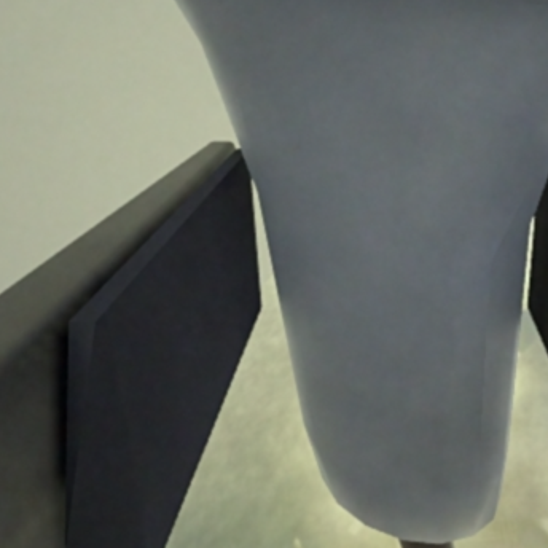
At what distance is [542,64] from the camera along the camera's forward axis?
52mm

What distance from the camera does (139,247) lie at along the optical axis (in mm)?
59

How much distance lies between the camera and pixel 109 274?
5.4cm

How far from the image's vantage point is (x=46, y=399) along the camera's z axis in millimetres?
46

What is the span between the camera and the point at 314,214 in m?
0.071

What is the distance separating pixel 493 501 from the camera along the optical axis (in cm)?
11.3

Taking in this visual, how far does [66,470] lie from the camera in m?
0.050

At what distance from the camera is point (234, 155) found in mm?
87

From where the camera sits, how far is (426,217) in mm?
66
